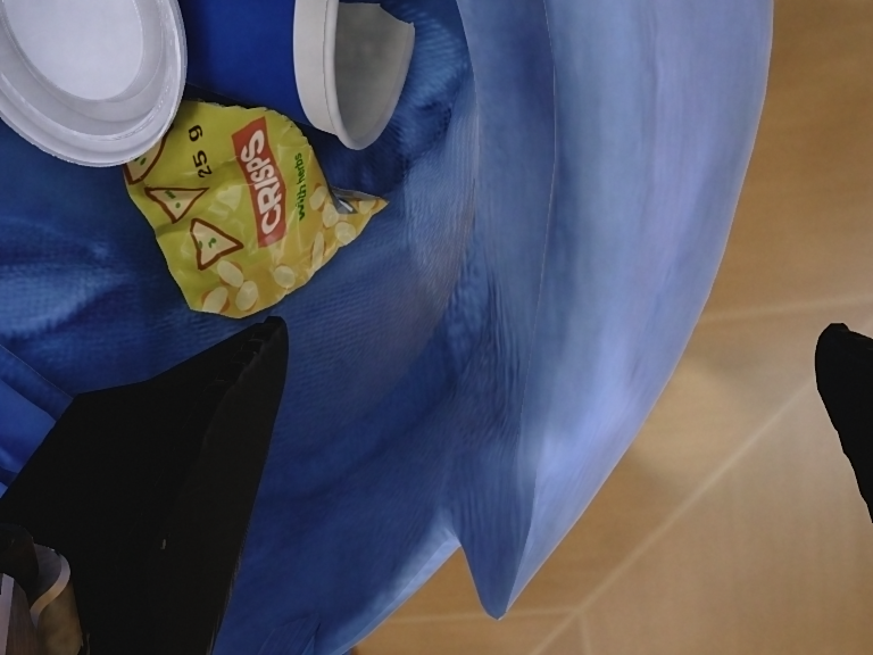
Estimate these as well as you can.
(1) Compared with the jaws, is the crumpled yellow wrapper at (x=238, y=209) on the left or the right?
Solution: Left
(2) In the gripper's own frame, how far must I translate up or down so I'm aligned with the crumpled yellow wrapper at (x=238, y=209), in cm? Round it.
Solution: 4 centimeters down
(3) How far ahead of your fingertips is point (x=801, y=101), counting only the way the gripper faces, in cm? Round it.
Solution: ~25 centimeters
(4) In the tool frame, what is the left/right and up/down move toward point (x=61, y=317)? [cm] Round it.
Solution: 14 centimeters left / 7 centimeters down
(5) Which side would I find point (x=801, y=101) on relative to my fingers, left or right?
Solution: Right
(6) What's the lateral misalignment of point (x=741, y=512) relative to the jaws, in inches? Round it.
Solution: 4 inches right
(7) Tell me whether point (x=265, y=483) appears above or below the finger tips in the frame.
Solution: Below
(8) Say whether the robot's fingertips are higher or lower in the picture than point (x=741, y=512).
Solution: Higher
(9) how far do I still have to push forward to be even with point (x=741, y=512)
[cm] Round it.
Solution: ~26 centimeters
